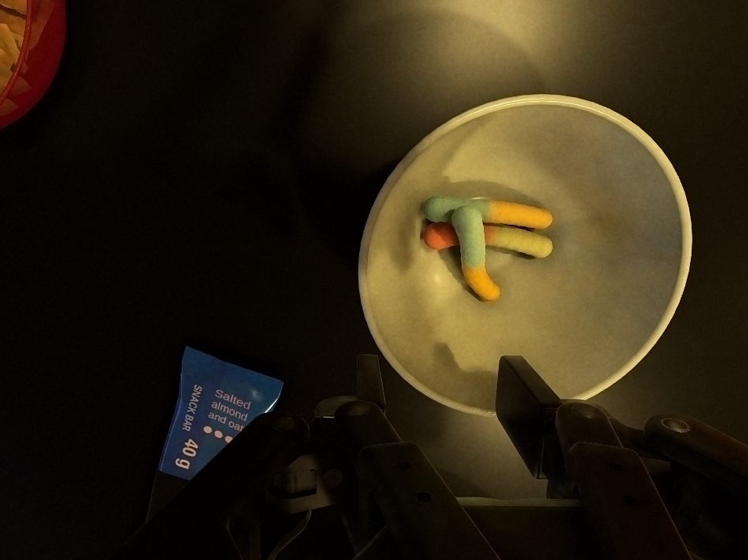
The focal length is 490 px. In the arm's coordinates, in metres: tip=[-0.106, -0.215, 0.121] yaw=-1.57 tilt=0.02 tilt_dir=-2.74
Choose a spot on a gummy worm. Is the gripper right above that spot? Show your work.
Gummy worm: at (502, 211)
Going straight down, the gripper lands at: (418, 333)
Error right in the image ≈ 0.032 m
Error up in the image ≈ 0.051 m
Image right, in the arm's axes = (cos(yaw), sin(yaw)) = (cos(-1.57), sin(-1.57)) = (0.001, -1.000)
Image up, in the arm's axes = (-sin(yaw), cos(yaw)) = (1.000, 0.001)
Move = error right × image right + error up × image up = 0.032 × (0.001, -1.000) + 0.051 × (1.000, 0.001) = (0.051, -0.032) m
New position = tip + move = (-0.106, -0.215) + (0.051, -0.032) = (-0.055, -0.247) m
Distance to move = √(0.051² + (-0.032)²) = 0.060 m
Lined up (within 0.02 m)? 0.060 ≥ 0.02, so no
